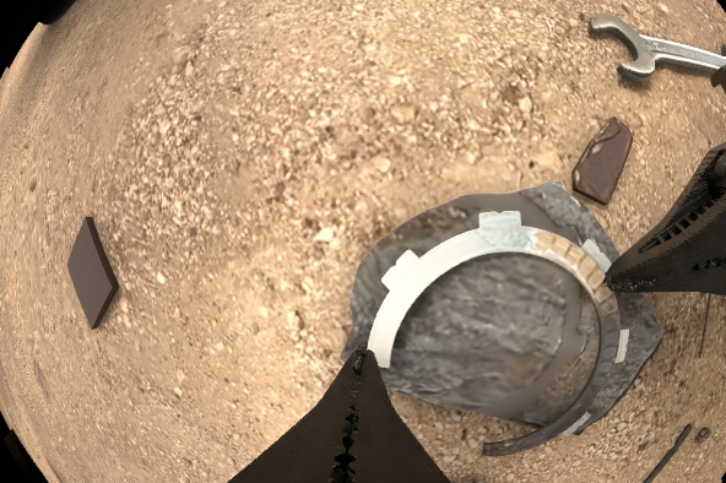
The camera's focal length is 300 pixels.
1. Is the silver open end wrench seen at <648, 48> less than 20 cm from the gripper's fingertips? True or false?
false
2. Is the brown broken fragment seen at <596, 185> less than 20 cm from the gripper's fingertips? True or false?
true
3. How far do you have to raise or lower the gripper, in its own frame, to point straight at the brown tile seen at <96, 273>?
1.2 cm down
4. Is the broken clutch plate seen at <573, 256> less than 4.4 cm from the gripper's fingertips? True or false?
false
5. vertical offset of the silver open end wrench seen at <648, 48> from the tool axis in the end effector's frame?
14.5 cm up
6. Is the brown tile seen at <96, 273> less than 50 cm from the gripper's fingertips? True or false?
true
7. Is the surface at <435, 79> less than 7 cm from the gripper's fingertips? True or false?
false
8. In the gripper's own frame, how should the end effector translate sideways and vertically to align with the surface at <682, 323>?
19.7 cm to the right and 1.8 cm down
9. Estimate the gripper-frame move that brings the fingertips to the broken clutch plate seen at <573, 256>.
7.7 cm to the right, 3.2 cm up and 1.4 cm forward
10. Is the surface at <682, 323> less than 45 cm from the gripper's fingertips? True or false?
true
